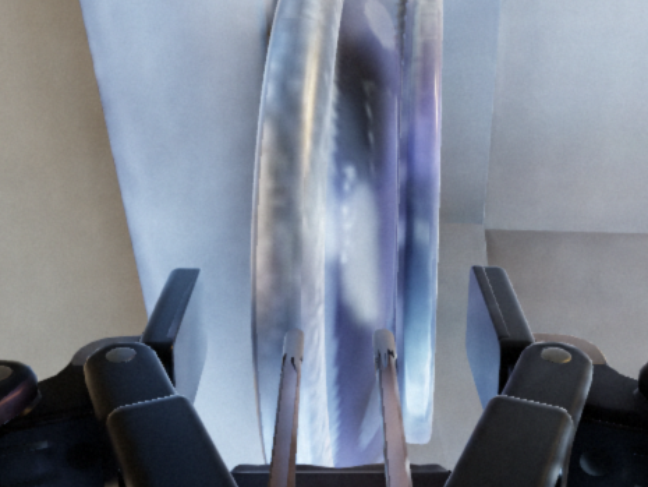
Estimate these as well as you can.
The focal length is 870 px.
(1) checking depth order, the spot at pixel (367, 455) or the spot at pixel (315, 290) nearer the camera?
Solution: spot at pixel (315, 290)
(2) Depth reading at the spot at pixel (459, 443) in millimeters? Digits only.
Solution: 709
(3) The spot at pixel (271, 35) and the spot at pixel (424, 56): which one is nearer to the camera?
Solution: spot at pixel (271, 35)
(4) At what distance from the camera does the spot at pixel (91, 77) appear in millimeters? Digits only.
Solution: 310
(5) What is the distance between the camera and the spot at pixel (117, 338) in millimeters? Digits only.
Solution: 162
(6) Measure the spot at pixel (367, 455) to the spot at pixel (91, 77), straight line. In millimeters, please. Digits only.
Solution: 175
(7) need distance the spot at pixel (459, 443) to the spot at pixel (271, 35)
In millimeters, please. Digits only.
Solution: 583
